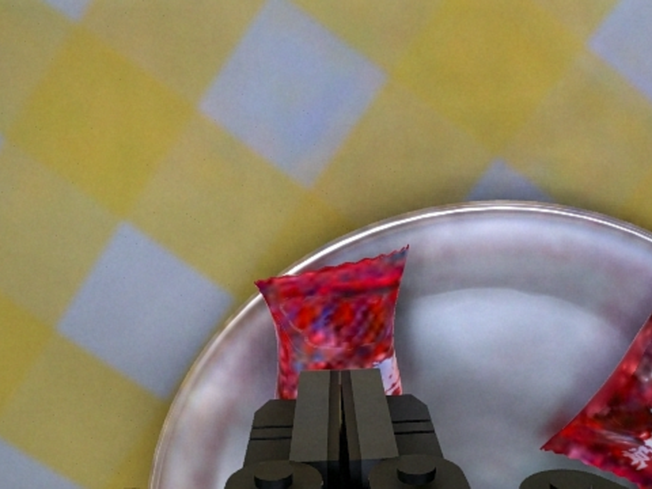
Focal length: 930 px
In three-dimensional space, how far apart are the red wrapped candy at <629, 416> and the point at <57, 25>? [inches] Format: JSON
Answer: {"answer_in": 5.4}
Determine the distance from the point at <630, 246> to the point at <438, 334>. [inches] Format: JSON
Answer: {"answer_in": 1.7}
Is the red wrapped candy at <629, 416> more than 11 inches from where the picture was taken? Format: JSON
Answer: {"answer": false}
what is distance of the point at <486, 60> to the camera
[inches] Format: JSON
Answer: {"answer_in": 7.2}
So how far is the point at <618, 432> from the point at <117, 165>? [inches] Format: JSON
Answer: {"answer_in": 4.5}
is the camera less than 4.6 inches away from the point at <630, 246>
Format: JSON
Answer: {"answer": false}
